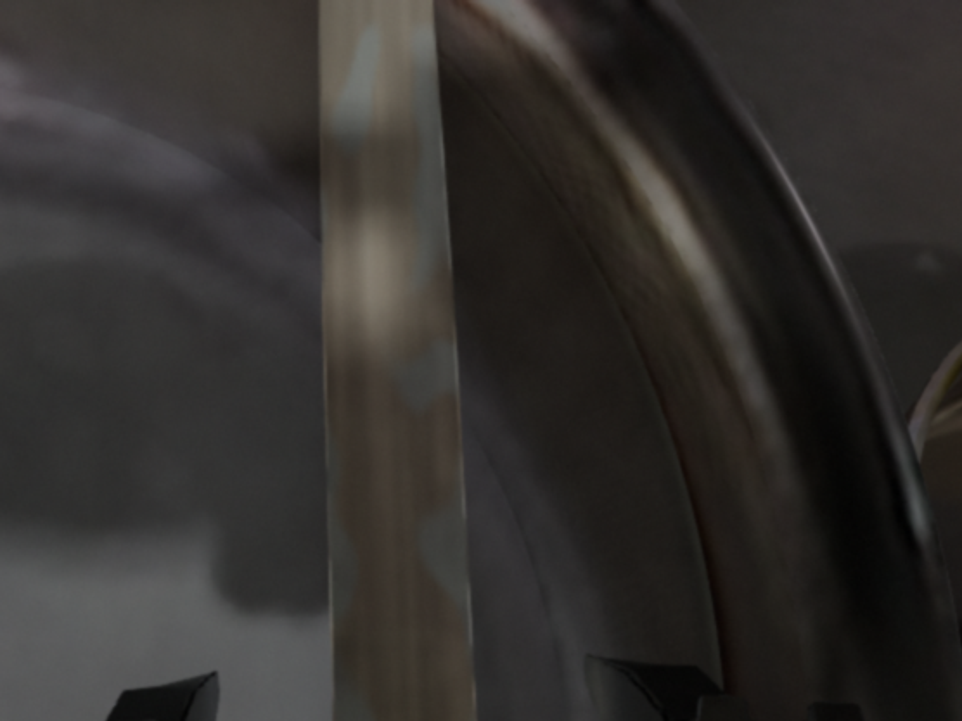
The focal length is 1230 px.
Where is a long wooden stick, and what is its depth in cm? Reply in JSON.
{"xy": [398, 146], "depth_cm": 24.8}
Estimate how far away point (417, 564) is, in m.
0.226
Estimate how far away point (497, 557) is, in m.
0.319
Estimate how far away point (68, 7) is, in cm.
34.7
